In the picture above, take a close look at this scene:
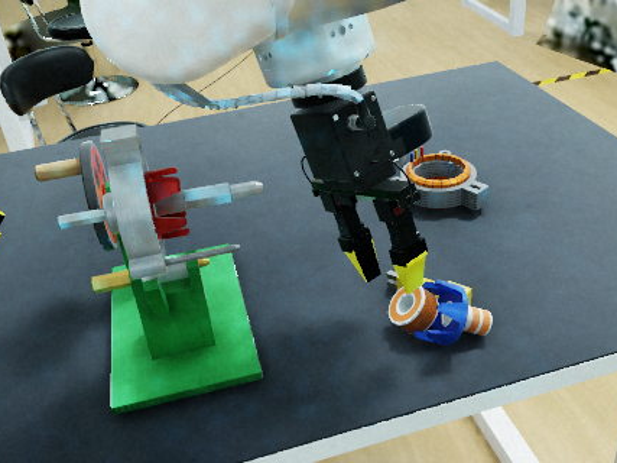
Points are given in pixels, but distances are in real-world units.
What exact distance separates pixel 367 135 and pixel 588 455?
1.14 meters

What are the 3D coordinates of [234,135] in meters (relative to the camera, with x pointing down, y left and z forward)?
(-0.150, 0.115, 1.084)

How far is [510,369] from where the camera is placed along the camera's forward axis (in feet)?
2.02

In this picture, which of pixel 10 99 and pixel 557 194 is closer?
pixel 557 194

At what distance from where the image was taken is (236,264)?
2.599ft

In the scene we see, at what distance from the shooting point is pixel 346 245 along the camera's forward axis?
0.66m

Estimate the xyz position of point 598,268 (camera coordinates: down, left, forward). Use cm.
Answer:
(3.9, -30.7, 72.3)

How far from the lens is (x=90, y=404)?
631 millimetres

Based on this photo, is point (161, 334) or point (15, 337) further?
point (15, 337)

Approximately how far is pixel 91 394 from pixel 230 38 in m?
0.38

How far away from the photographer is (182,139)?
1088mm

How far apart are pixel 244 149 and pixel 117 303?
37.9 cm

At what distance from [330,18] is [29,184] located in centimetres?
69.3

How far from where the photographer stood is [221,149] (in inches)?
41.14

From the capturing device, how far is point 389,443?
149.8 cm

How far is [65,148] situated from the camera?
1100 millimetres

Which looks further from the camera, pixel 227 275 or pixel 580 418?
pixel 580 418
